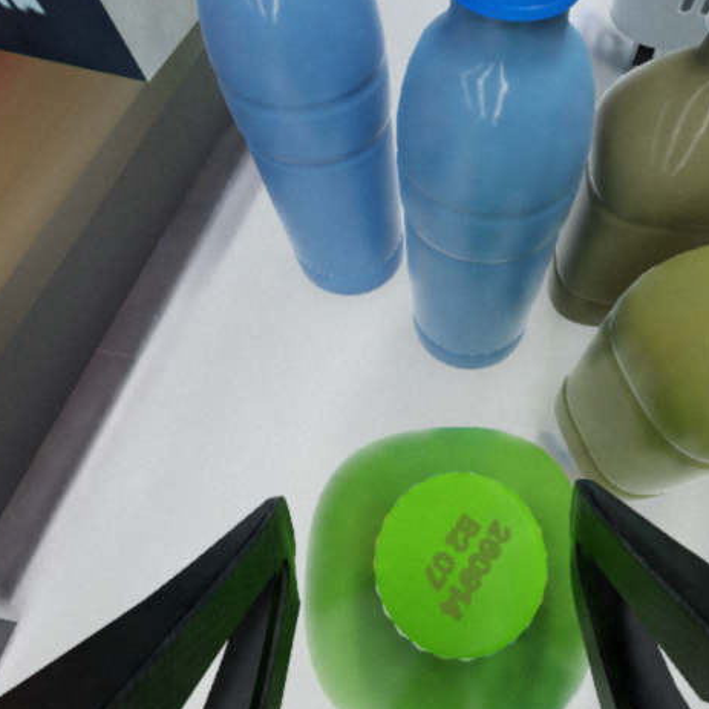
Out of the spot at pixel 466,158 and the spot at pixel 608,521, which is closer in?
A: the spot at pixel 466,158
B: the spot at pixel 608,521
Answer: B
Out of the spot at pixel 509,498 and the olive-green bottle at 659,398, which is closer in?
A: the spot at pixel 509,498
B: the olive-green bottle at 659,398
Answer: A
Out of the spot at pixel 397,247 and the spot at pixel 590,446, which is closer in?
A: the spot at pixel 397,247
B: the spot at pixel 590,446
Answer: B
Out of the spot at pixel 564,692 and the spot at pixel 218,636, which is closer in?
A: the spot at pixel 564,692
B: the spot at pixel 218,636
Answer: B
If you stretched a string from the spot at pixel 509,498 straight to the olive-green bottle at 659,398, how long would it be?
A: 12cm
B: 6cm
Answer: A
